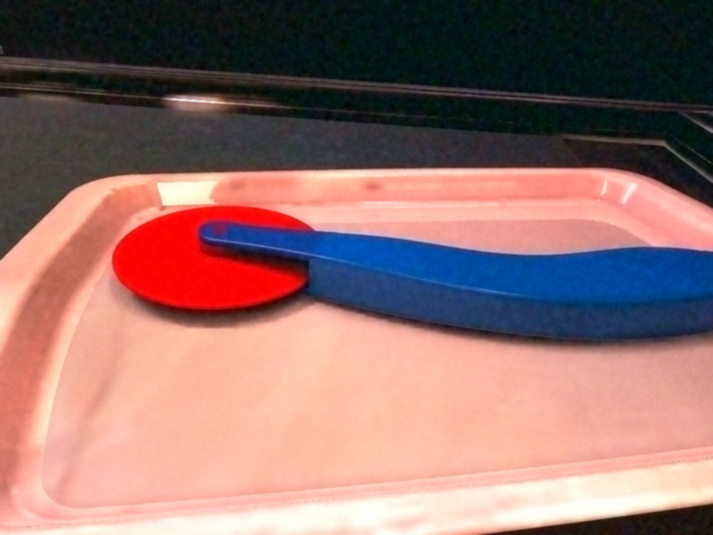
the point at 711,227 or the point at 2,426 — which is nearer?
the point at 2,426

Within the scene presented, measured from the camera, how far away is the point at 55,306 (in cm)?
13.5

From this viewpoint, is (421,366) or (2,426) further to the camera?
(421,366)

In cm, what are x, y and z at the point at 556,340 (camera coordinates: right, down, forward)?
(5.0, 1.8, 13.8)

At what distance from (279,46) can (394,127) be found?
0.276 feet

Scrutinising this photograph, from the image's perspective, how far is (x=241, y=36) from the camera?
1.042ft

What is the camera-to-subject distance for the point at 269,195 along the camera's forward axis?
0.658 feet

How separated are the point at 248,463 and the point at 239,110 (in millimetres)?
250

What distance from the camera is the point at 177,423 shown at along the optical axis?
108 mm

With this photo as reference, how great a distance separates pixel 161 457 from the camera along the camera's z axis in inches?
4.00

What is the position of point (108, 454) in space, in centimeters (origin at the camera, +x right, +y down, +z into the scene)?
(-4.6, 3.4, 10.2)

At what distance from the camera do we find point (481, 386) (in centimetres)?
12.2

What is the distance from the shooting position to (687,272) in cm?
14.5

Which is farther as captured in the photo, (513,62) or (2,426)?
(513,62)

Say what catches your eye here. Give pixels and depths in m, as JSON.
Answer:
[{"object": "blue handled utensil", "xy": [215, 256], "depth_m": 0.152}]

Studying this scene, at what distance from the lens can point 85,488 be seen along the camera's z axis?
95mm

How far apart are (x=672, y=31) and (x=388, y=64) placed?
0.508ft

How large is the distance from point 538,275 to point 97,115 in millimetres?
257
